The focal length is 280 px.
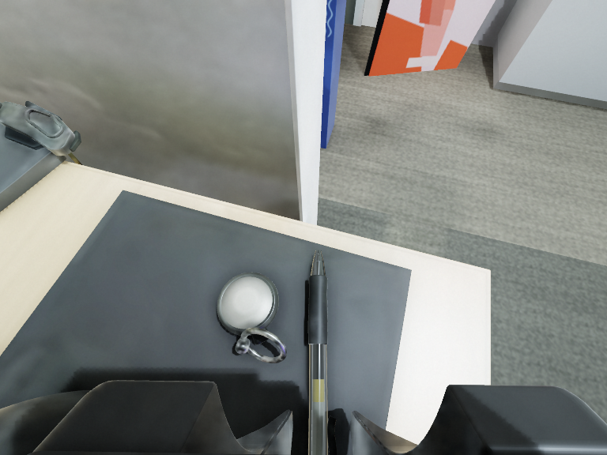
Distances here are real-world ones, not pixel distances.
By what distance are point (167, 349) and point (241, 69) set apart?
0.239 meters

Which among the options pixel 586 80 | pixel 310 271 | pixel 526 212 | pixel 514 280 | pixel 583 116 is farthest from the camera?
pixel 583 116

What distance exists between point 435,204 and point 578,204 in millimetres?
572

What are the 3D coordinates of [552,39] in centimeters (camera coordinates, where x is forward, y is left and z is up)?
(111.4, -102.5, 77.0)

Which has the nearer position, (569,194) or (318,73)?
(318,73)

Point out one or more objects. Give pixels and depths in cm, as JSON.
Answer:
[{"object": "round metallic disc", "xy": [238, 300], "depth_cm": 16.2}, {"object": "black pen", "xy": [318, 334], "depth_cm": 15.2}]

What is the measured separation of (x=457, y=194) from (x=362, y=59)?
0.919 meters

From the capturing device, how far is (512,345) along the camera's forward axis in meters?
0.852

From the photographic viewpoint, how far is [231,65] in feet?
0.864

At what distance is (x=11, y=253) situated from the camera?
0.210 meters

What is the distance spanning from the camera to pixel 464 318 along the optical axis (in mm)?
181

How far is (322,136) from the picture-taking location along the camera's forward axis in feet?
3.818

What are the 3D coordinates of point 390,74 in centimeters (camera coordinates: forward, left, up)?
(144.3, -45.7, 79.4)

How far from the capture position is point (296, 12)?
215mm

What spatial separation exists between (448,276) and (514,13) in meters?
1.814

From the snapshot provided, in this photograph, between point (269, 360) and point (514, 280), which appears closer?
point (269, 360)

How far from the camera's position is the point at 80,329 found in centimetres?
16.8

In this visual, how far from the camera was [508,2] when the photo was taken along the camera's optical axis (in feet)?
4.450
